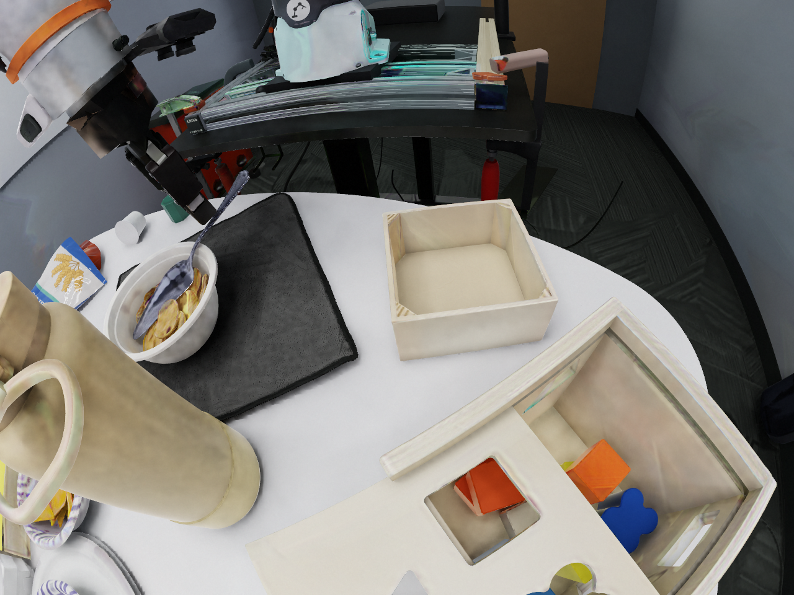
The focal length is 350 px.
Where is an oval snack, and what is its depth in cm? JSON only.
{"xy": [172, 308], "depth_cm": 31.4}
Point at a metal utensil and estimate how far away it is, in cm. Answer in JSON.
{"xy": [177, 284], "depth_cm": 33.3}
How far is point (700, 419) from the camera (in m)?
0.12
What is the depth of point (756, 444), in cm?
70.7
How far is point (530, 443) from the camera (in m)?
0.13
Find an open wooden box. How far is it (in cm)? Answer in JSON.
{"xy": [505, 299], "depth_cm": 33.0}
